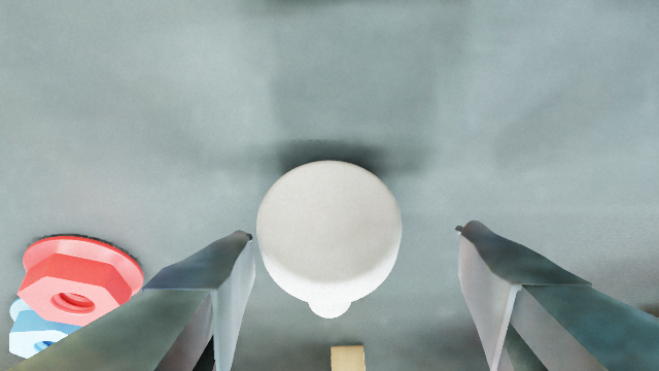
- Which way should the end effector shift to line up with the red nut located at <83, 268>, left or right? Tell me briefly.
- Confirmed: left.
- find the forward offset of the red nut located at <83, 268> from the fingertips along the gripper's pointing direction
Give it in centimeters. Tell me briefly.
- 1.8 centimetres or so.
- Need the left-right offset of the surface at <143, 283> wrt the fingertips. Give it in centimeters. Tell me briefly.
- For the surface at <143, 283>: 6.8 centimetres to the left.
